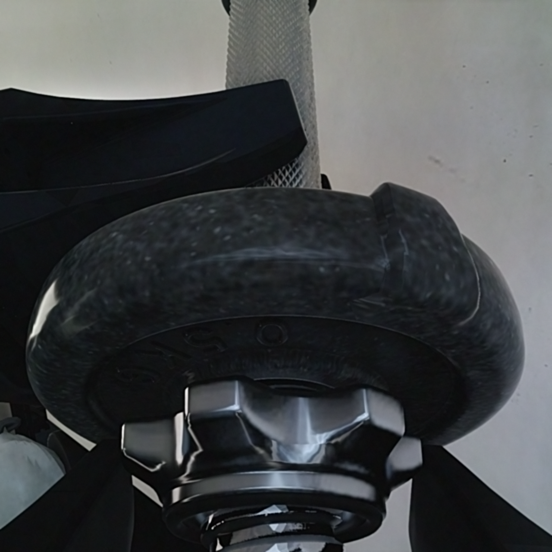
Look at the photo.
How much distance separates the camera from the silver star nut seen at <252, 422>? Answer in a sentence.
In this image, the depth of the silver star nut seen at <252, 422> is roughly 9.0 cm.
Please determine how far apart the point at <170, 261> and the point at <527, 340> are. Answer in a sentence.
Measured in 3D, the distance from the point at <170, 261> to the point at <527, 340> is 25.5 cm.
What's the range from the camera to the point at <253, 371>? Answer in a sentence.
The z-distance from the camera to the point at <253, 371> is 10.2 cm.
